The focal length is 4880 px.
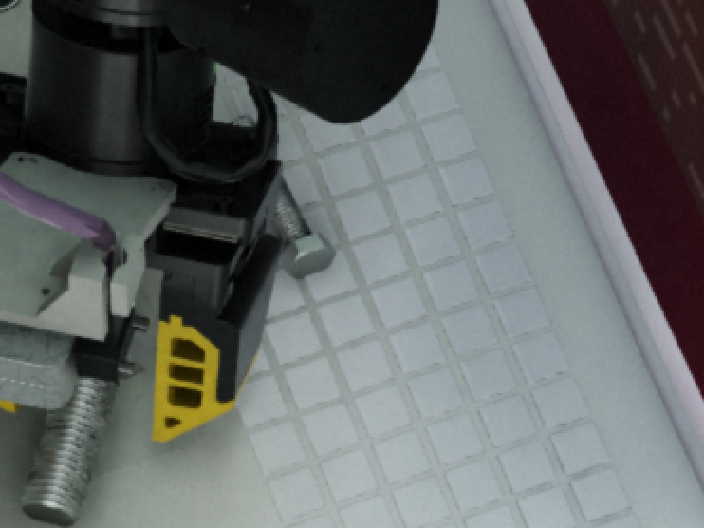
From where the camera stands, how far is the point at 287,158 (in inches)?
63.45

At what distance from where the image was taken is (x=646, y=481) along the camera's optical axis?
5.110 ft

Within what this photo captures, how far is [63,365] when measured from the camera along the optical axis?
4.678 ft

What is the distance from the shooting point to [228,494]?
1.548 m

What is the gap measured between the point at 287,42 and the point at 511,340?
0.224 meters

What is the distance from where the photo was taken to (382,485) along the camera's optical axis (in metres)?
1.552

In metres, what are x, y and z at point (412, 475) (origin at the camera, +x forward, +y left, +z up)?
(1.553, -0.019, -0.067)

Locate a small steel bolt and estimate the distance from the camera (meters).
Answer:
[317, 247], 1.579 meters

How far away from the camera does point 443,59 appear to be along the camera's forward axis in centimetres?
163.6

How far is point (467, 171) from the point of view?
1.612 meters

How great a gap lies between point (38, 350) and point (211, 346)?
3.22 inches

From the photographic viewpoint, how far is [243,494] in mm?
1548

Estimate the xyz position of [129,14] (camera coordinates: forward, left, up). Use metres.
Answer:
(1.444, 0.066, 0.074)

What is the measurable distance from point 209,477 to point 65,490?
50 mm
